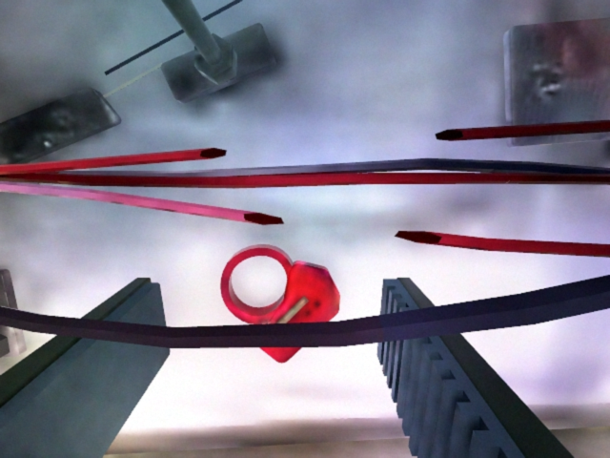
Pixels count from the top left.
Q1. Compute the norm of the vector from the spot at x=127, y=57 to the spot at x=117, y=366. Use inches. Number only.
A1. 4

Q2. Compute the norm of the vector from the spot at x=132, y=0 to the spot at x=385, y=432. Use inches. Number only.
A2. 8

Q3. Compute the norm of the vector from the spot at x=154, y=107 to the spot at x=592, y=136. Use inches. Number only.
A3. 6

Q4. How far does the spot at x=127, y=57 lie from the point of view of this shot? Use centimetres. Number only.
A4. 10

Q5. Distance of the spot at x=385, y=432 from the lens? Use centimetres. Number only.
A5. 12

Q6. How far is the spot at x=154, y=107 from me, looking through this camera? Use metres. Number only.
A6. 0.10

